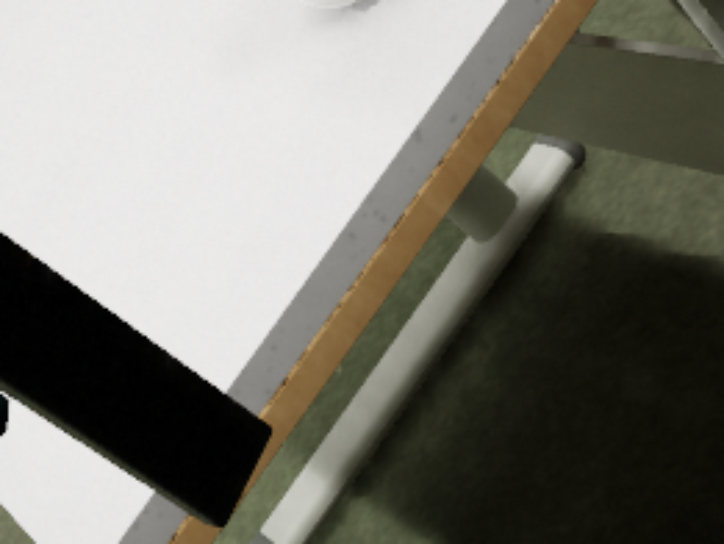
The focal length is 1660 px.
Pixel (436, 104) is how far from the camera? Answer: 0.74 m.
I want the depth gap: how far behind pixel (48, 120) is pixel (570, 95)? Answer: 0.16 m.
Where along the depth axis is pixel (439, 356), counting from the camera? Answer: 1.66 m.
camera to pixel (42, 384) distance pls Answer: 0.25 m.
Please report the distance between the lens and pixel (364, 398). Answer: 1.67 m.
How far does pixel (331, 476) lie from the point of view of this shot? Answer: 1.63 m.
Q: distance between pixel (42, 384) and pixel (331, 476)? Answer: 1.39 m.
